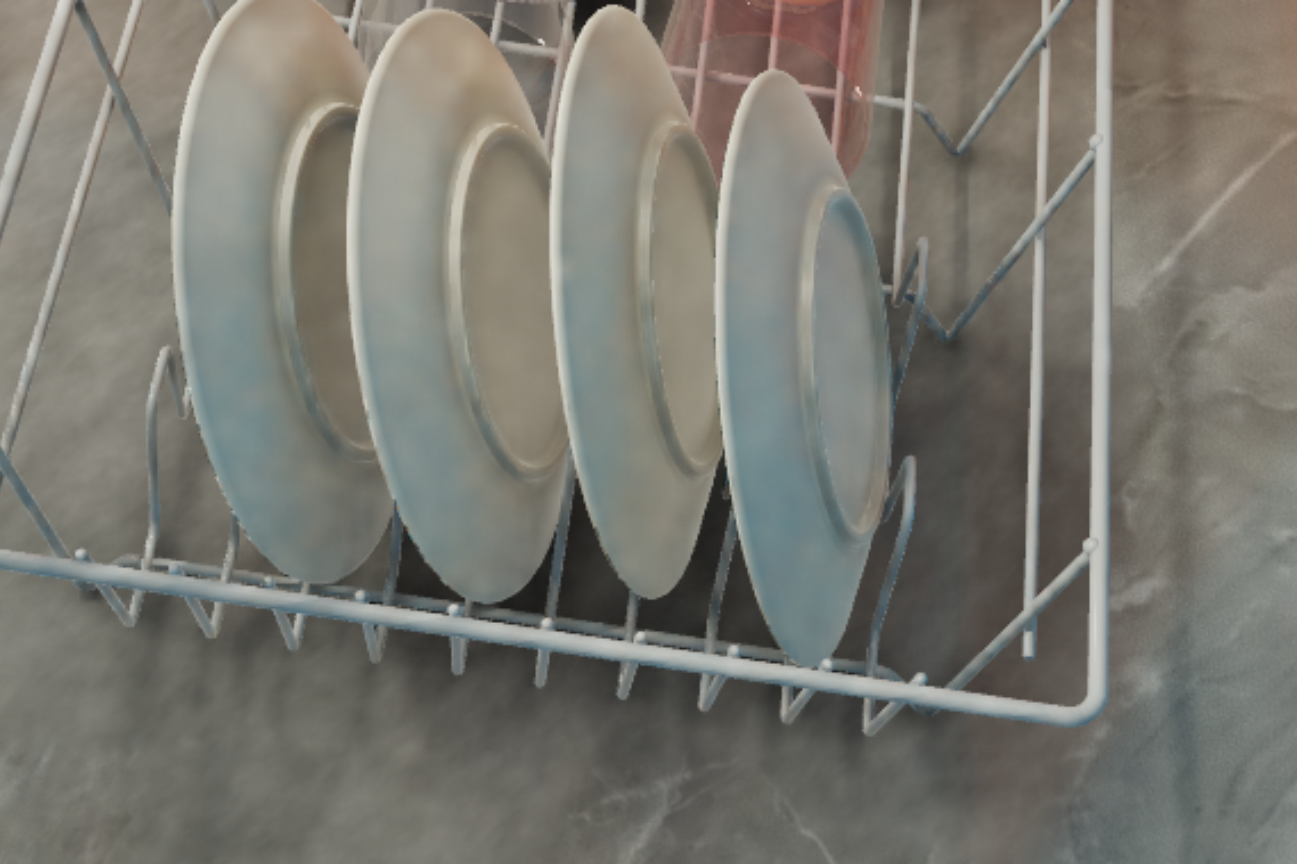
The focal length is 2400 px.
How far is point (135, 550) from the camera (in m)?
0.78
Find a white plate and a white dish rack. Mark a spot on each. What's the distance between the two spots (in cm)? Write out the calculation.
White plate: at (646, 281), depth ≈ 68.2 cm
White dish rack: at (707, 666), depth ≈ 63.9 cm
Offset in the image plane ≈ 10.6 cm
Depth offset = 68.2 − 63.9 = 4.3 cm
Distance = √(offset in the image plane² + depth offset²) = √(10.6² + 4.3²) = 11.4 cm
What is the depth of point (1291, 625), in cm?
79.3
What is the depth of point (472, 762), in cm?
74.6
